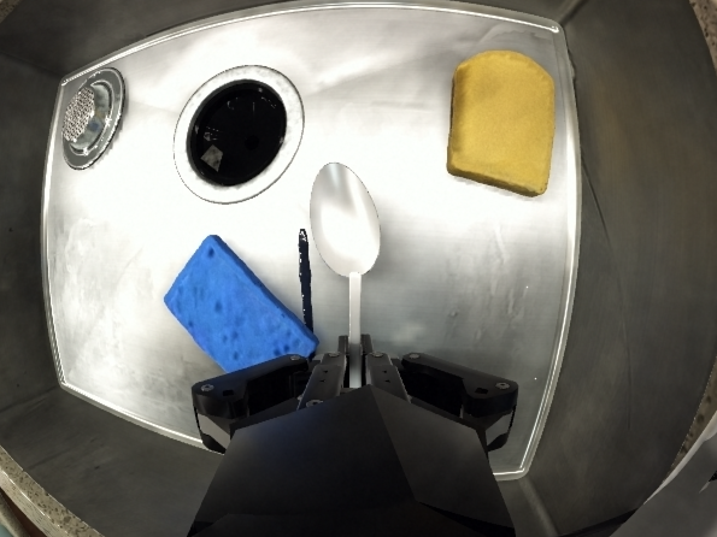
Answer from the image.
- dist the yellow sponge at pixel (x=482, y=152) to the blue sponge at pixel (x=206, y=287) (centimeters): 21
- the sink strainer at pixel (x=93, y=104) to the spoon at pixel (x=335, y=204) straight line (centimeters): 27
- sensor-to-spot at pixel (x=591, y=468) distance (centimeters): 13
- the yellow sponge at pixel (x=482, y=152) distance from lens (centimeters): 17
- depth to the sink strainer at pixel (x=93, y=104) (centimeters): 19
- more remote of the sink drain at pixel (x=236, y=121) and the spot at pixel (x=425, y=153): sink drain at pixel (x=236, y=121)
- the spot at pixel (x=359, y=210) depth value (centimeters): 18
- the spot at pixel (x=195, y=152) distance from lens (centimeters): 22
